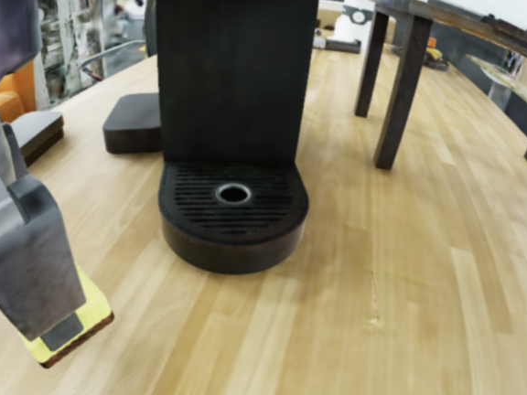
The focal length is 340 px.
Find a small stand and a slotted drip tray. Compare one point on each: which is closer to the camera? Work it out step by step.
Small stand: at (409, 64), depth ~ 28.3 cm
Slotted drip tray: at (184, 200), depth ~ 25.4 cm
Compare the depths: 25.4 < 28.3
Answer: slotted drip tray
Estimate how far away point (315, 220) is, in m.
0.293
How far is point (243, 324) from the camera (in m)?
0.213
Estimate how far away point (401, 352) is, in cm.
20.0
